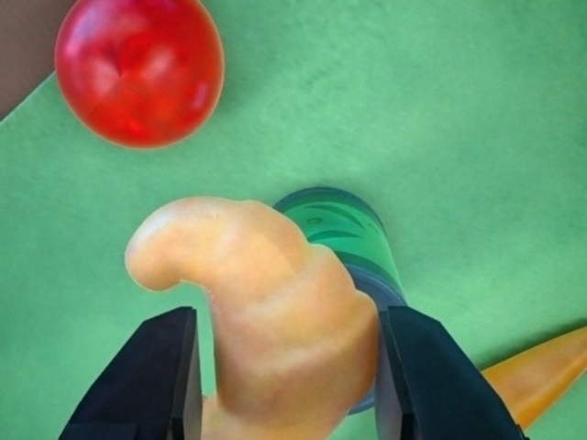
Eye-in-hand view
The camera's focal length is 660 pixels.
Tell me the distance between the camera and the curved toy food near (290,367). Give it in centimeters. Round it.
12
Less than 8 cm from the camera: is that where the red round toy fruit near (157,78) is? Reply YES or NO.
NO
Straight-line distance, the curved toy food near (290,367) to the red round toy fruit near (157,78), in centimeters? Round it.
8
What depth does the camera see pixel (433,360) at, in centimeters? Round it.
11
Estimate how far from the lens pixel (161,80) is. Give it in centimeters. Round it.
16
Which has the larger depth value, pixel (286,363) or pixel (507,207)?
pixel (507,207)
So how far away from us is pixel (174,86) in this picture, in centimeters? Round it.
16
